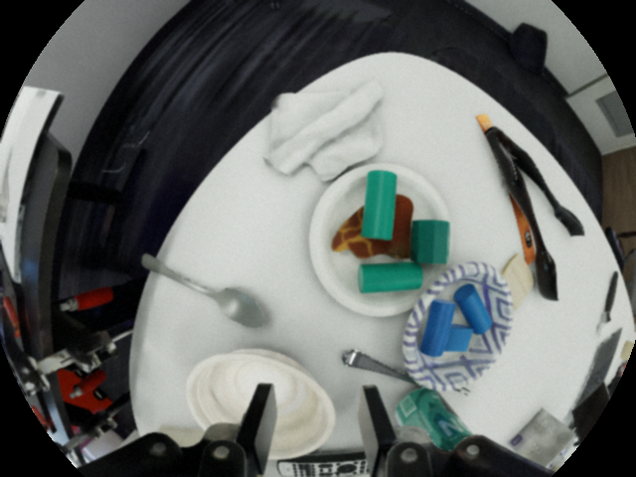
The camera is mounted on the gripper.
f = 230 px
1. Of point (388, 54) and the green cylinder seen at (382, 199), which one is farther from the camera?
point (388, 54)
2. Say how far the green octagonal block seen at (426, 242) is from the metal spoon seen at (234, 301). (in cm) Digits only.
20.2
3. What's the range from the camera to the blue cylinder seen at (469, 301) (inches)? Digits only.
8.0
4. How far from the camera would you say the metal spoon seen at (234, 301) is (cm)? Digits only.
22.8
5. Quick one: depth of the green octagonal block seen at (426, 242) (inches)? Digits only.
7.7
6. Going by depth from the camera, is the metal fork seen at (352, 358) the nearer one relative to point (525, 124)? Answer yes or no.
yes
